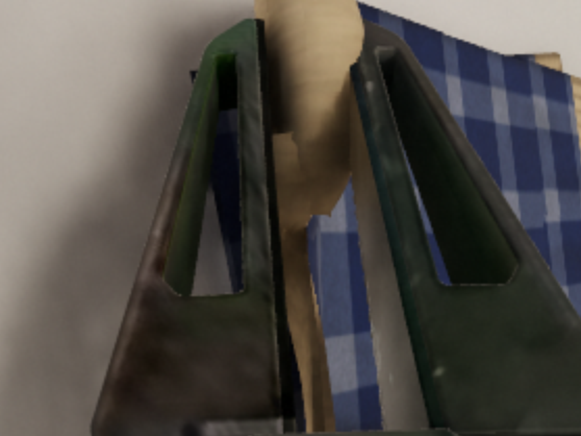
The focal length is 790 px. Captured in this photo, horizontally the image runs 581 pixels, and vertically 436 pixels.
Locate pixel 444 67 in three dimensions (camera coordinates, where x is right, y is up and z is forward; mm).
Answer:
(52, 52, 269)

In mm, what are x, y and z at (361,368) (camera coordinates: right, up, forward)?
(18, -39, 214)

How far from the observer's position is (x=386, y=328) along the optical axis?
92mm

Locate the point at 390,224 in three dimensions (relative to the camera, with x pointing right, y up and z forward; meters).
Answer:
(0.011, 0.000, 0.089)

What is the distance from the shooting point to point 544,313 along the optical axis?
3.14 inches

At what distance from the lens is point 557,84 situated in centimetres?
35.7

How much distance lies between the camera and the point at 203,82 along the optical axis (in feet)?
0.35

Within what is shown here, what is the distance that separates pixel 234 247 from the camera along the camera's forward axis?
188 mm

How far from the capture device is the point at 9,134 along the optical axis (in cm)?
15.2

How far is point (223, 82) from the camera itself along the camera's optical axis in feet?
0.38

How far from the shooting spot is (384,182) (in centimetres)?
9.4

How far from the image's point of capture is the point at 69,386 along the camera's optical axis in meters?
0.16
